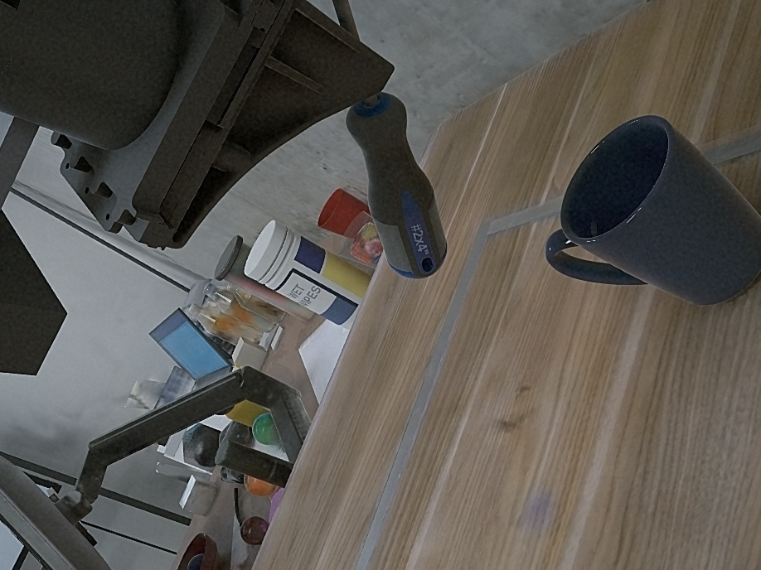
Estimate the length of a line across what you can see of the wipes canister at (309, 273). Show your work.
Real size ≈ 10.3 cm
Opposite edges: (294, 301), (323, 248)
Size in pixels = √((323 - 294)² + (301 - 248)²) = 60 px
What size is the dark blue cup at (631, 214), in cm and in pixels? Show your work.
Real size ≈ 12.1 cm
Opposite edges: (580, 163), (720, 303)
Size in pixels = √((720 - 580)² + (303 - 163)²) = 198 px
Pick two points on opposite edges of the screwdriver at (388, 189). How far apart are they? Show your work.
Real size ≈ 3.1 cm
Opposite edges: (367, 196), (426, 177)
Size in pixels = √((426 - 367)² + (196 - 177)²) = 62 px
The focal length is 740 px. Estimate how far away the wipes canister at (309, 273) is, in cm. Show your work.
Depth = focal length · real size / size in pixels = 740 · 10.3 / 60 = 127.0 cm
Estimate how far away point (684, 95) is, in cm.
58.9
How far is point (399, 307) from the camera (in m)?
0.870
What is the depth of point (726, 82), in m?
0.552
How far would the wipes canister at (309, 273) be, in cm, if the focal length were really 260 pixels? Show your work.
Depth = focal length · real size / size in pixels = 260 · 10.3 / 60 = 44.6 cm
